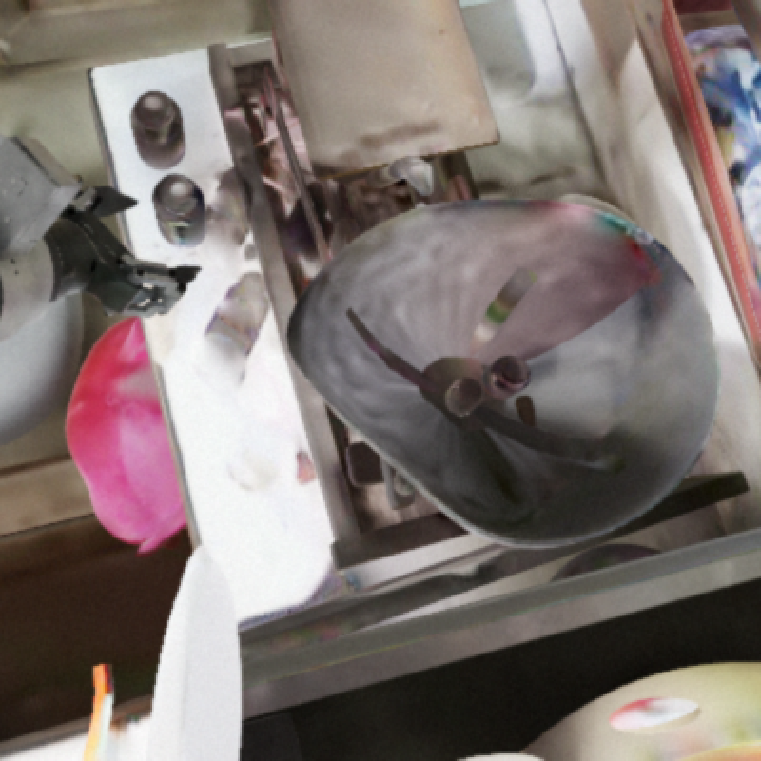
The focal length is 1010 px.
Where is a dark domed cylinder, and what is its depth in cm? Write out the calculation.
Location: (185, 219)
Edge pixels: (156, 217), (205, 205)
Span in the image = sqrt((205 - 156)^2 + (217 - 205)^2) = 50 px
Physical span: about 4.6 cm
Distance from the camera = focal length * physical span / span in the image = 1010 * 4.6 / 50 = 92.9 cm
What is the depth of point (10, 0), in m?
1.796
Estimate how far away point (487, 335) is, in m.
0.854
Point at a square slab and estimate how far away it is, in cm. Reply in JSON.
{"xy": [352, 90], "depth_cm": 85.1}
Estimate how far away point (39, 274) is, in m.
0.578
